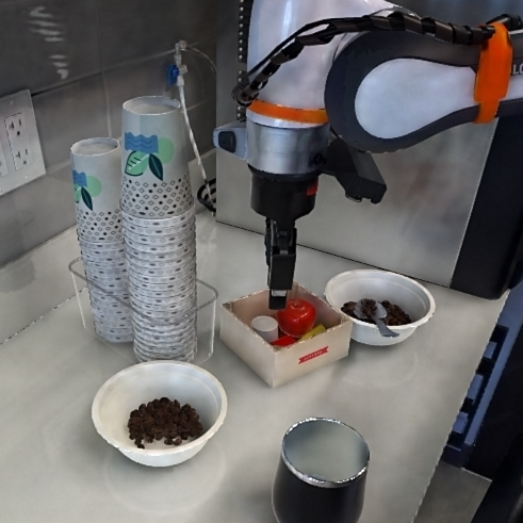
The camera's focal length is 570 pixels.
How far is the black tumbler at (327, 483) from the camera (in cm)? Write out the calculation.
True size ~ 8.3 cm
Edge pixels: (274, 473), (365, 491)
Apparent size = sqrt((365 - 274)**2 + (491 - 473)**2) = 93 px
Distance from the camera = focal length * true size / apparent size = 570 * 8.3 / 93 = 50.9 cm
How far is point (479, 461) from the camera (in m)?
1.74
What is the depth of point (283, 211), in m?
0.63
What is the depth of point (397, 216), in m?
0.92
